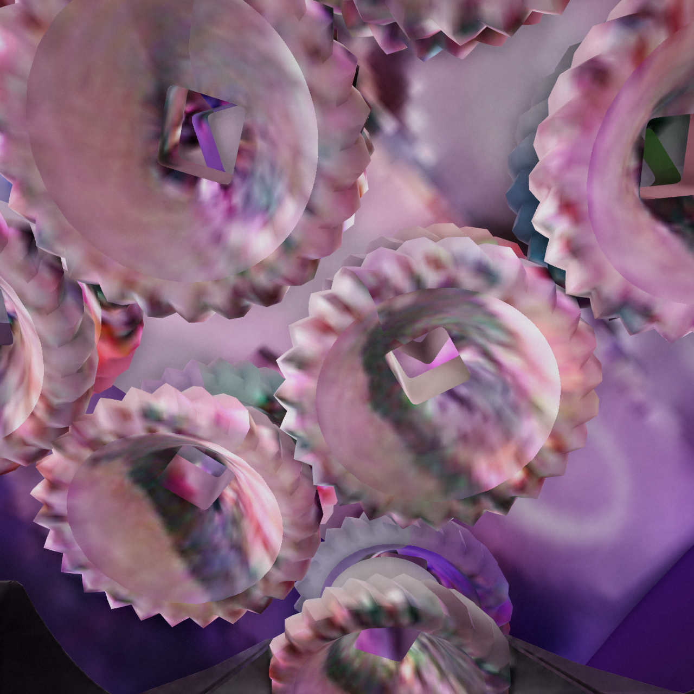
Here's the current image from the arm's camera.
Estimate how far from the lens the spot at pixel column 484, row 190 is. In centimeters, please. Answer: ~14.4 cm.
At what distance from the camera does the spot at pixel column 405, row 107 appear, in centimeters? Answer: ~13.7 cm.
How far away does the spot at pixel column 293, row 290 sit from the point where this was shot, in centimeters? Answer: ~15.8 cm.
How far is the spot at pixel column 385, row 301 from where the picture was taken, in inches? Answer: ~3.9 in.
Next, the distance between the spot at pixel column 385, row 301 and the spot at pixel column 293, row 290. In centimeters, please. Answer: ~6.4 cm.
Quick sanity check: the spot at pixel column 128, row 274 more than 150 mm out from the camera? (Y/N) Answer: N.
